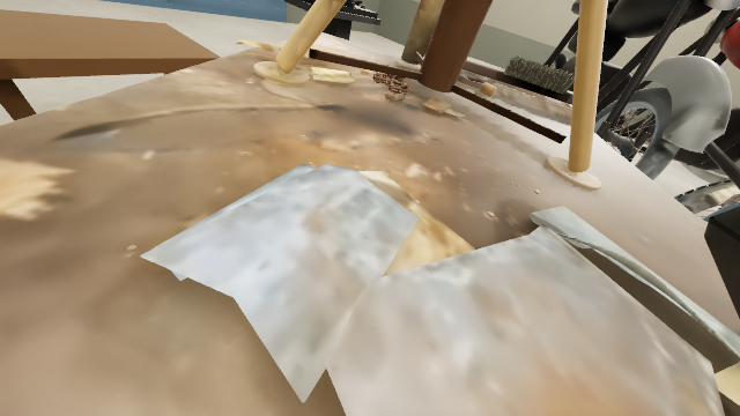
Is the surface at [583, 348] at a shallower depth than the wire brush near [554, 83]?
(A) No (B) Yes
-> (B) Yes
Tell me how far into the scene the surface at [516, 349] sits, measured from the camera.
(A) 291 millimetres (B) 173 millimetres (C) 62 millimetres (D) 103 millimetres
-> (C) 62 millimetres
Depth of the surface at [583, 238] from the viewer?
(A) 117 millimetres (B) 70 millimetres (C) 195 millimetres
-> (A) 117 millimetres
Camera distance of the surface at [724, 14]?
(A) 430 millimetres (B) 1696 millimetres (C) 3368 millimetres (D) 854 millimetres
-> (D) 854 millimetres
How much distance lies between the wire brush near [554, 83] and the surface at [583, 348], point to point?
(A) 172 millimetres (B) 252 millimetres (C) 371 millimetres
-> (C) 371 millimetres
